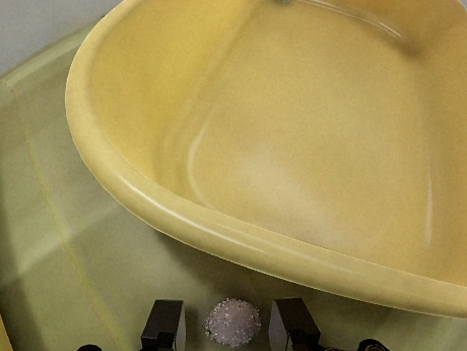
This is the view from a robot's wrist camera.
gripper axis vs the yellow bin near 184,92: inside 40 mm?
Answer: Nope.
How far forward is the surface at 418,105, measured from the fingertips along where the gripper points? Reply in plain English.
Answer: Along where the gripper points, the separation between its tips and the surface at 418,105 is 74 mm.
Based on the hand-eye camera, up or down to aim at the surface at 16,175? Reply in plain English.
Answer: From the wrist cam's viewpoint, getting the tool on the surface at 16,175 means going up.
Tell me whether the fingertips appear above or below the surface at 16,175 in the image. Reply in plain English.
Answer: In the image, the fingertips are below the surface at 16,175.
